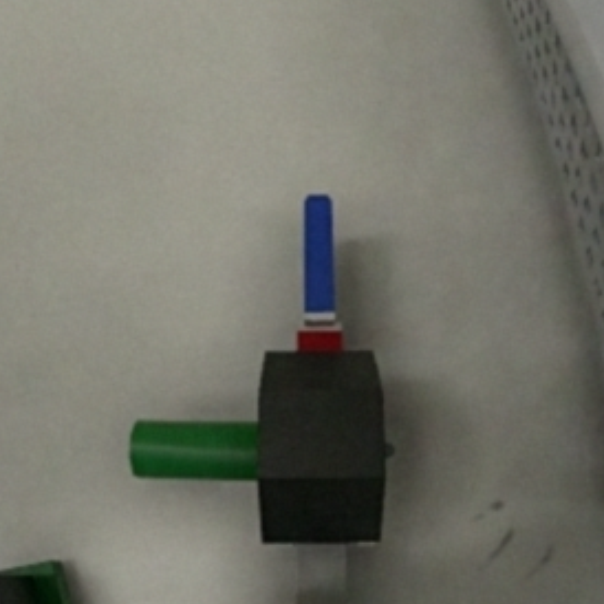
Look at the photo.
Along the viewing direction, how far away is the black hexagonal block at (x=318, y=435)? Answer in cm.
about 13.6 centimeters
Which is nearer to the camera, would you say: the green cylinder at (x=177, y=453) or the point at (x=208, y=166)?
the green cylinder at (x=177, y=453)
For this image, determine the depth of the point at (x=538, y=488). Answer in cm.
about 17.6 centimeters
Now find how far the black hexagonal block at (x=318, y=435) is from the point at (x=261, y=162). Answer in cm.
about 12.0 centimeters
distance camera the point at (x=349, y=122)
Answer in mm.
about 230 millimeters
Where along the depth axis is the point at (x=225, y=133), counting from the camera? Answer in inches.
about 9.0 inches
